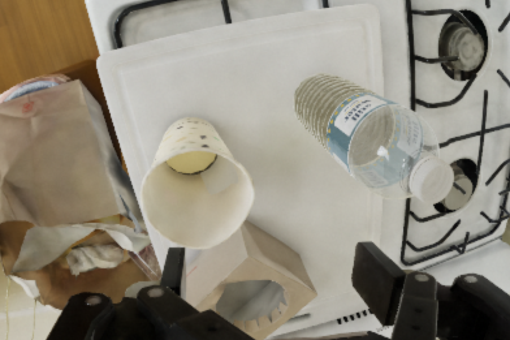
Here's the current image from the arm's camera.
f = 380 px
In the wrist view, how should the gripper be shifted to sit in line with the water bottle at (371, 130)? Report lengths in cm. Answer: 8.0 right and 5.1 up
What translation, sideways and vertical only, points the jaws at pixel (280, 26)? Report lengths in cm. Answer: 4.6 right and 13.8 up
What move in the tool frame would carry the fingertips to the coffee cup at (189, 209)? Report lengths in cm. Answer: 4.0 left, 3.2 down and 17.9 forward
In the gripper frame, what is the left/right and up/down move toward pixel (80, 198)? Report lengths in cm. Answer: 20.8 left and 7.7 down
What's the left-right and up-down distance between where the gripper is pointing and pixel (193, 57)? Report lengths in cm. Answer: 3.7 left and 10.6 up
